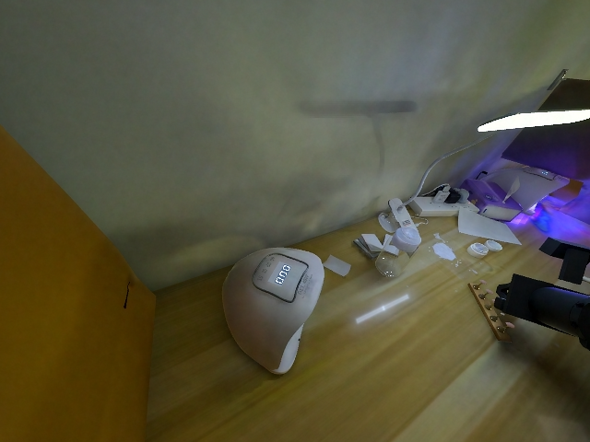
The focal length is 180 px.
Depth of the white paper sheet at 483,225 from the viewer (inches)? Round it. About 22 inches
How far off is the white paper sheet at 483,225 from the spot at pixel 368,181 (inches)? Round it. About 16 inches
How much is the distance from the white power strip at 445,210 to the white nail lamp at 258,321 (inches)? Round it. About 25 inches
What's the straight distance from the white desk lamp at 572,115 over to the spot at pixel 428,13 (inches)? Round it. About 10 inches
camera to the spot at pixel 368,181 distance pls
I need it in inches. Round it. About 19 inches
Can you see whether the white power strip at 445,210 or the white desk lamp at 572,115 is farther from the camera? The white power strip
Which is further off, the white nail lamp at 258,321 or the clear plastic bottle at 396,251? The clear plastic bottle
Can you tell me which is farther away, the spot at pixel 65,321 or the purple tissue box at 496,207? The purple tissue box at 496,207
